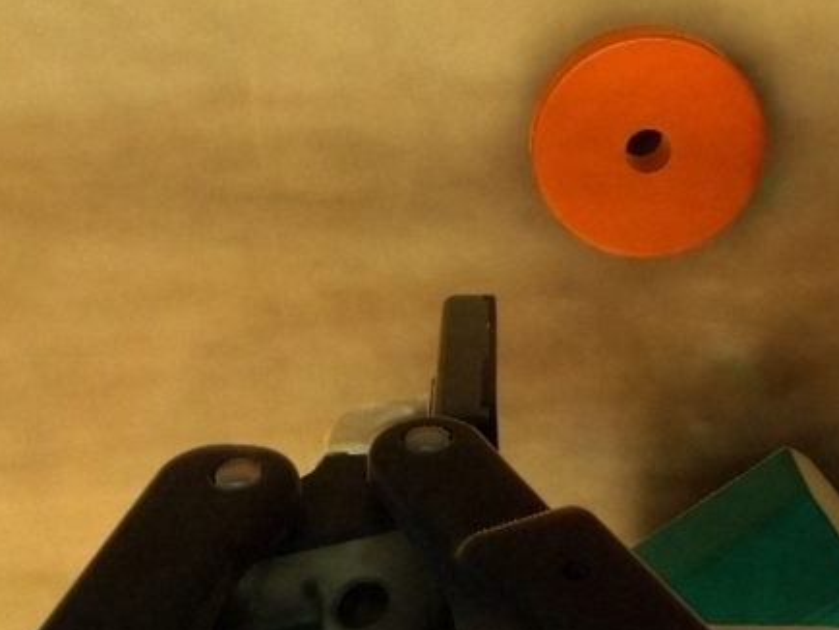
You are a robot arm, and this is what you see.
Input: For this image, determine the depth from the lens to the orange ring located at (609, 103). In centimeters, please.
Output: 18.5 centimeters.
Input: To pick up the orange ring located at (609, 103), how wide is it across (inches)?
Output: 1.5 inches.
